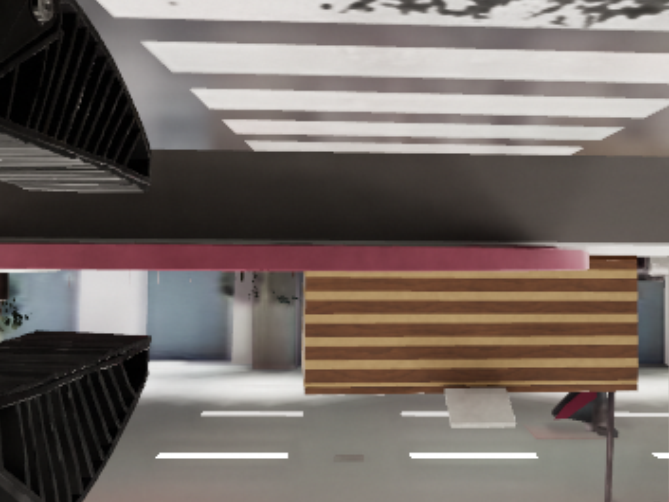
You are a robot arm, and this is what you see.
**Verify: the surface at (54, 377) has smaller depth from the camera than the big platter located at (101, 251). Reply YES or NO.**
YES

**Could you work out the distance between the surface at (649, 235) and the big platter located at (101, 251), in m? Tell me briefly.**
Best guess: 0.140 m.

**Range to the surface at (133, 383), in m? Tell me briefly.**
Close to 0.192 m.

